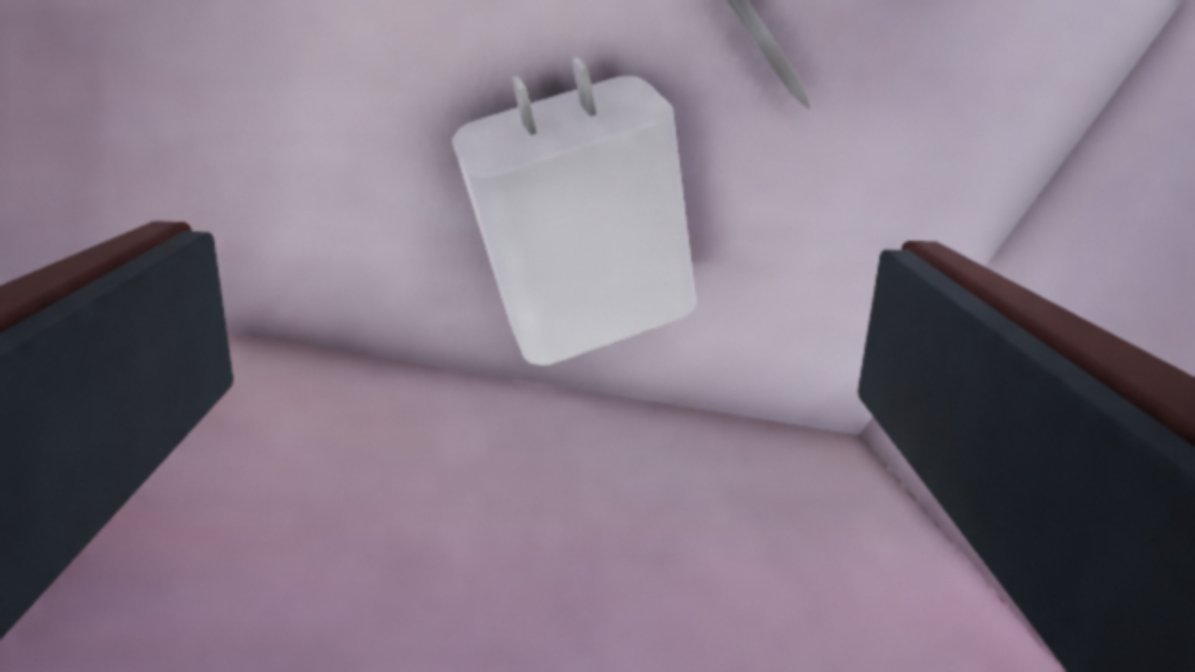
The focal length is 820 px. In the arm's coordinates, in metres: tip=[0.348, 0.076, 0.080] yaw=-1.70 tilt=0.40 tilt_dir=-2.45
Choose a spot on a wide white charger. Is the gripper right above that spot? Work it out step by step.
Wide white charger: at (587, 264)
Where the gripper would land: (450, 82)
Gap right in the picture ≈ 0.021 m
Gap up in the picture ≈ -0.030 m
Picture right, in the arm's axes = (cos(yaw), sin(yaw)) = (cos(-1.70), sin(-1.70)) = (-0.129, -0.992)
Picture up, in the arm's axes = (-sin(yaw), cos(yaw)) = (0.992, -0.129)
Move = gap right × picture right + gap up × picture up = 0.021 × (-0.129, -0.992) + (-0.030) × (0.992, -0.129) = (-0.032, -0.017) m
New position = tip + move = (0.348, 0.076) + (-0.032, -0.017) = (0.316, 0.059) m
Distance to move = √((-0.032)² + (-0.017)²) = 0.036 m
Lined up (within 0.02 m)? 0.036 ≥ 0.02, so no
